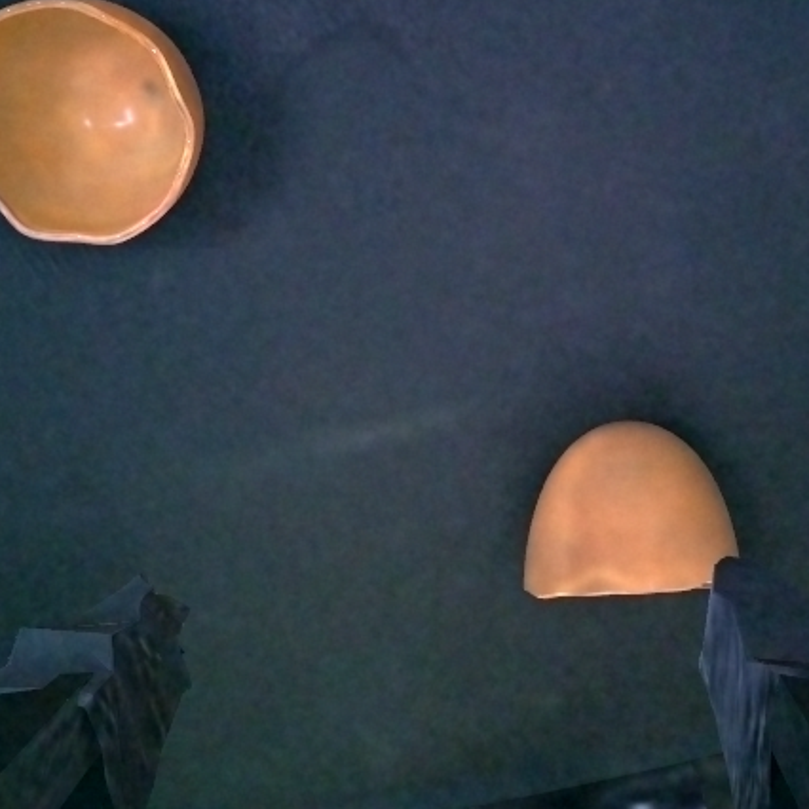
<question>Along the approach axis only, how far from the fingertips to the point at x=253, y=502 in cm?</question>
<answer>11.5</answer>
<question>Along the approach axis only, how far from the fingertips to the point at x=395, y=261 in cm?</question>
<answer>11.5</answer>
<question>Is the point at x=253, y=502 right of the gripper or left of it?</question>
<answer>left</answer>
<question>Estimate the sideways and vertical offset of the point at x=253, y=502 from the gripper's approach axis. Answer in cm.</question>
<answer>left 4.9, down 5.3</answer>
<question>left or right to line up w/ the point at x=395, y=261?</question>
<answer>left</answer>
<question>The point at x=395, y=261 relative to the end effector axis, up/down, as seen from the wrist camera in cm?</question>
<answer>up 0.3</answer>
